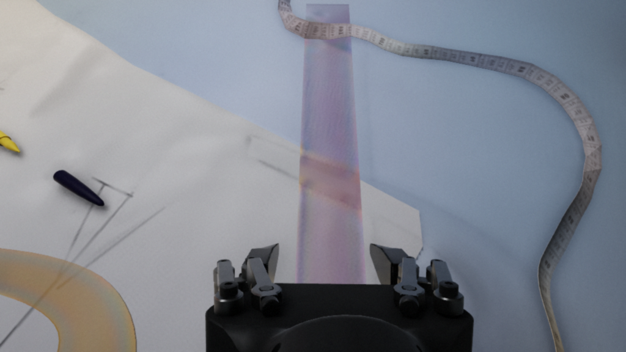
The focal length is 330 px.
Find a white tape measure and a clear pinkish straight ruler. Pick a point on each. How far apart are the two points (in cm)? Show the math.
White tape measure: pixel (595, 152), depth: about 29.4 cm
Clear pinkish straight ruler: pixel (324, 100), depth: about 32.2 cm
Offset in the image plane: about 24.9 cm
Depth offset = 32.2 - 29.4 = 2.8 cm
Straight-line distance = sqrt(offset in the image plane^2 + depth offset^2) = sqrt(24.9^2 + 2.8^2) = 25.1 cm
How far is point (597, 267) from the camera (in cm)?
24.8
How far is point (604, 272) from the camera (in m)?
0.25
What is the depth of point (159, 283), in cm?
23.8
